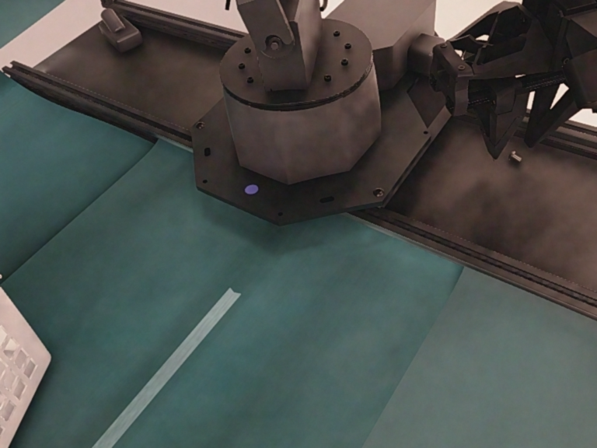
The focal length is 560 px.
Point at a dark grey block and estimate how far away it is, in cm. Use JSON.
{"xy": [125, 32], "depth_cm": 71.6}
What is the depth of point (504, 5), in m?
0.41
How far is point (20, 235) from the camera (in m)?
0.53
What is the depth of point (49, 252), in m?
0.50
